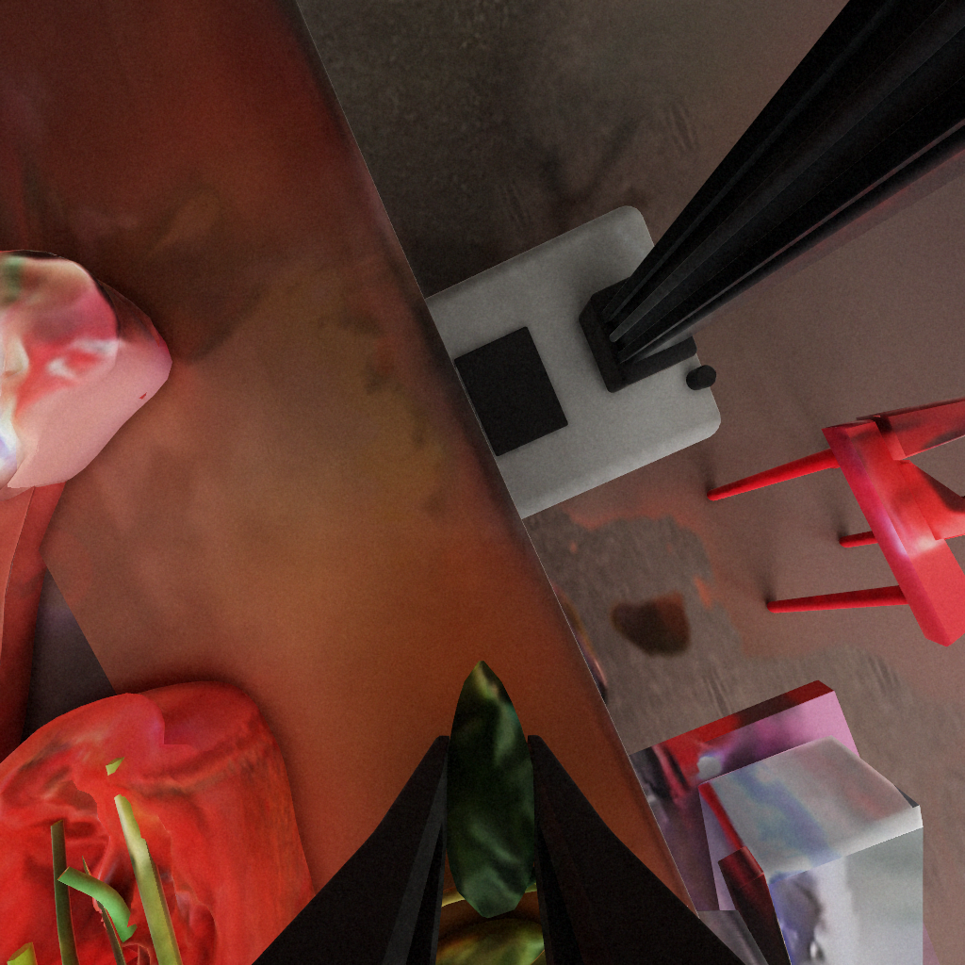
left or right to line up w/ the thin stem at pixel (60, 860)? Left, I think.
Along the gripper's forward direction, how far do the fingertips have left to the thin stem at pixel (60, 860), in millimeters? I'd say 27 millimeters.
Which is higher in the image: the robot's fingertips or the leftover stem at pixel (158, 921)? In the image, the robot's fingertips appear higher than the leftover stem at pixel (158, 921).
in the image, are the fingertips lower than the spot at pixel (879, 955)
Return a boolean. False.
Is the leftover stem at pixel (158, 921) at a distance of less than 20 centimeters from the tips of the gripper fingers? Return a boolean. true
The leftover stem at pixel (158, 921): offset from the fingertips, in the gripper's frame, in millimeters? It's 104 millimeters to the left, 71 millimeters down and 17 millimeters forward in the gripper's frame.
